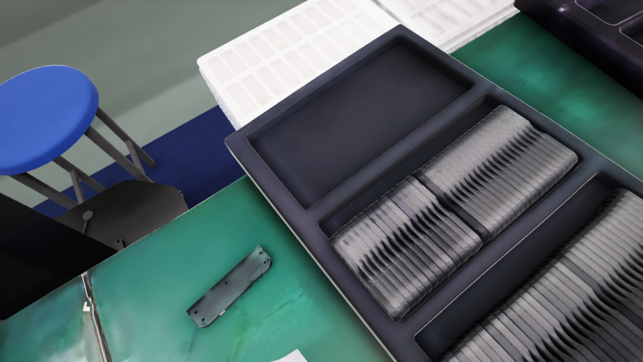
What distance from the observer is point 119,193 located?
0.951 m

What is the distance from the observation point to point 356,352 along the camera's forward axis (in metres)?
0.251

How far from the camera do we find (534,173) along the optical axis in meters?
0.266

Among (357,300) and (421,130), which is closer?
(357,300)

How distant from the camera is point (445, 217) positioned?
0.258 meters

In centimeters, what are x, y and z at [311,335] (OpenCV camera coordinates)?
(-0.8, 11.3, 26.0)

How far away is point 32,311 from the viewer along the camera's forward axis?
0.296 m

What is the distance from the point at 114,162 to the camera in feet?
4.384

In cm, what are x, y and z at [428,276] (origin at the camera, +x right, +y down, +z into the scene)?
(7.3, 6.5, 24.0)

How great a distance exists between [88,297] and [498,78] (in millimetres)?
427

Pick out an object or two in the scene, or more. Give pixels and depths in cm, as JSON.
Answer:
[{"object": "stacked grey curved plates", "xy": [422, 238], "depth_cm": 25.3}, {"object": "blue stool", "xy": [60, 105], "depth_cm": 84.3}]

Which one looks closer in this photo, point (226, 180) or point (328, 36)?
point (328, 36)

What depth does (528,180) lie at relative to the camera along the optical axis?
264 millimetres

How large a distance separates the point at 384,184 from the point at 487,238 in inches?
3.52

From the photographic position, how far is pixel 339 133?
33.3 cm

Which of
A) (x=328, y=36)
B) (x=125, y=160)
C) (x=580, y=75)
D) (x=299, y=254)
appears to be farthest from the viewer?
(x=125, y=160)

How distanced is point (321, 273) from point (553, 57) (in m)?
0.318

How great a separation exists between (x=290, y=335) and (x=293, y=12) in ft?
1.874
